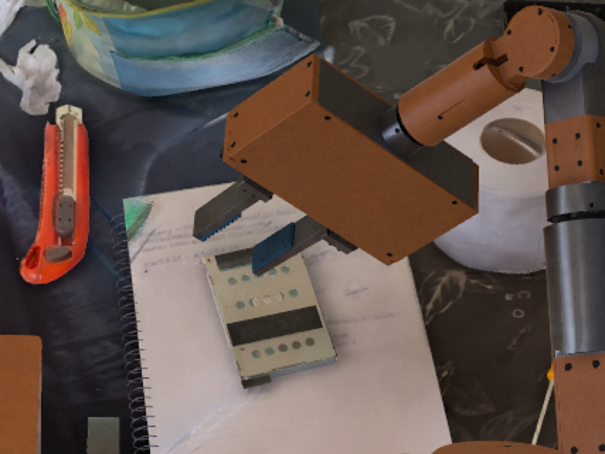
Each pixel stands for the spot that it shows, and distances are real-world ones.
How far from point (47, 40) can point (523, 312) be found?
1.491 ft

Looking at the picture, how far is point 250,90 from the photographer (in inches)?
85.90

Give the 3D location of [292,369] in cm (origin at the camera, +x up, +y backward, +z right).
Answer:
(-10.5, -197.4, -0.7)

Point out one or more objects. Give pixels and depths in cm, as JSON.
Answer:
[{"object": "colourful lunch bag", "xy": [131, 61], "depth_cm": 211.5}, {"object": "silver hard drive", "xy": [295, 339], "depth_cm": 198.3}, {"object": "orange utility knife", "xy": [71, 176], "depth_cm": 209.2}]

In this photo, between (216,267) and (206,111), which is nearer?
(216,267)

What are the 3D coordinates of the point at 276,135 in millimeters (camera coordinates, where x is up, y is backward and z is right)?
(61, -1781, -17)

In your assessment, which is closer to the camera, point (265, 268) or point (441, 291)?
point (265, 268)

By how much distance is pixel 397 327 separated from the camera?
2004 mm

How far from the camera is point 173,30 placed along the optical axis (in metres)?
2.104

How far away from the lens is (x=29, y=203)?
2.095 m

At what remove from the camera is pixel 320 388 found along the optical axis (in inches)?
77.61

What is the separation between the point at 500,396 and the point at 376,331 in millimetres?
109

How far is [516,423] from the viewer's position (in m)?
2.010

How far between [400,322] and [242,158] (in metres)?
0.263

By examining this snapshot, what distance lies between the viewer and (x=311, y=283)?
2.013 metres

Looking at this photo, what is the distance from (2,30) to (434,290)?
1.373 feet

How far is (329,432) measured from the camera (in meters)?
1.949

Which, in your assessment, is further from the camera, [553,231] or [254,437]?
[254,437]
